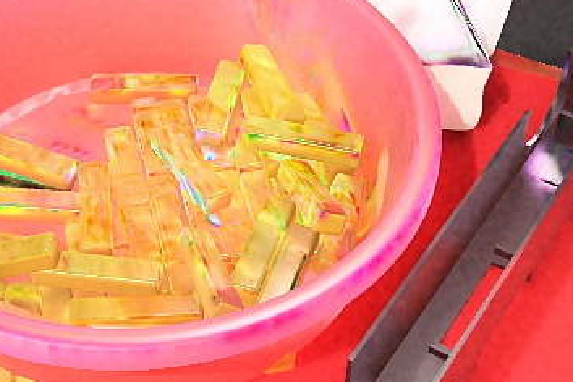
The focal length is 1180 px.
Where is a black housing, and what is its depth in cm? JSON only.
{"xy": [502, 229], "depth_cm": 35.7}
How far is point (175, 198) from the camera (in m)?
0.363
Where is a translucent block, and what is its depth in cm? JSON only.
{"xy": [152, 84], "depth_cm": 40.3}
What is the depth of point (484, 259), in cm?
34.8
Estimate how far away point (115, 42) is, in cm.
41.4
